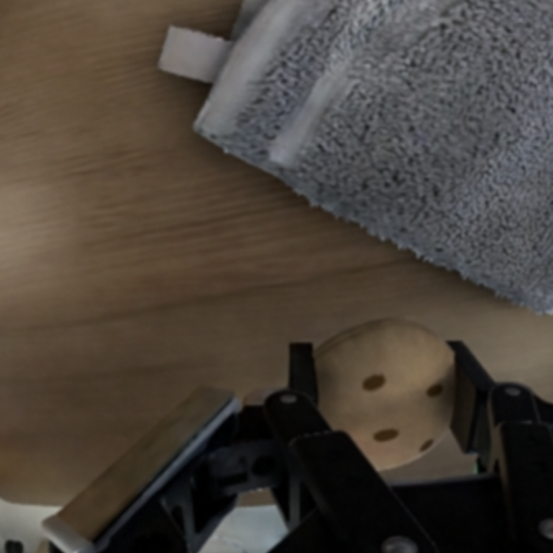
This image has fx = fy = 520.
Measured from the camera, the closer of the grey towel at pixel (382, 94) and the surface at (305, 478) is the surface at (305, 478).
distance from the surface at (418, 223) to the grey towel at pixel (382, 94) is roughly 0.050 metres
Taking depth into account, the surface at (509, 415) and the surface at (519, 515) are 0.041 metres apart.
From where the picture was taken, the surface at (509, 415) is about 0.110 metres away.
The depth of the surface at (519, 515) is 0.073 metres.
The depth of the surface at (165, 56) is 0.173 metres.
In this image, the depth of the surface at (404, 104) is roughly 0.176 metres.
